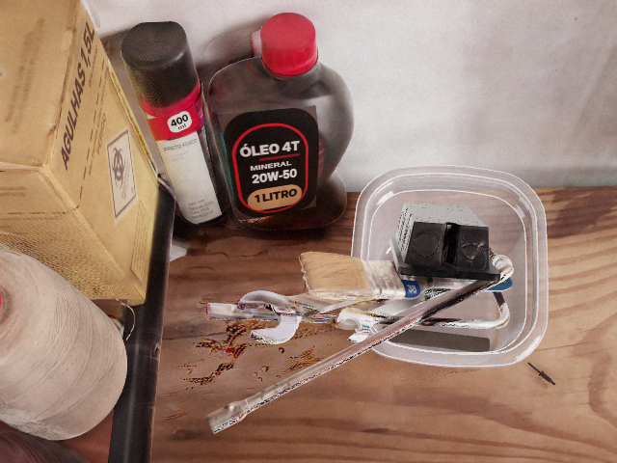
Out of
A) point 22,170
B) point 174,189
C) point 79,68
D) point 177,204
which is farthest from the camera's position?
point 177,204

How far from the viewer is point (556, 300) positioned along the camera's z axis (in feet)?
2.315

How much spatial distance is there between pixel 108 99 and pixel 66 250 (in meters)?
0.120

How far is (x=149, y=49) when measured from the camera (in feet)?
1.828

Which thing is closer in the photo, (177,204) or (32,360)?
(32,360)

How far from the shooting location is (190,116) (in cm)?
60.7

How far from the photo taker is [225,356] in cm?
69.9

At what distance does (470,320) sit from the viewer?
24.93 inches

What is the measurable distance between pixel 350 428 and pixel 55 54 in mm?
402

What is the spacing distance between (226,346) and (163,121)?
0.229 metres

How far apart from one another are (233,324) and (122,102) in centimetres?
24.0

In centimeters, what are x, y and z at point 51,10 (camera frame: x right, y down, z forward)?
(-17.6, -15.2, 50.1)

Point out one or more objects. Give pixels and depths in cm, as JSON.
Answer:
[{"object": "black oil bottle", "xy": [308, 140], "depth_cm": 61.0}, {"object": "black plastic block", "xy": [425, 247], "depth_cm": 59.0}]

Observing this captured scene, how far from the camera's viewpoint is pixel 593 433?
65.0 centimetres

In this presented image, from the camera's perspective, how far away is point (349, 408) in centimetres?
67.1

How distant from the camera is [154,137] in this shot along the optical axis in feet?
2.081

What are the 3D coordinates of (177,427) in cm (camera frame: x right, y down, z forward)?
(-12.0, 18.0, 67.0)

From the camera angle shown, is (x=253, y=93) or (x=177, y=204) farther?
(x=177, y=204)
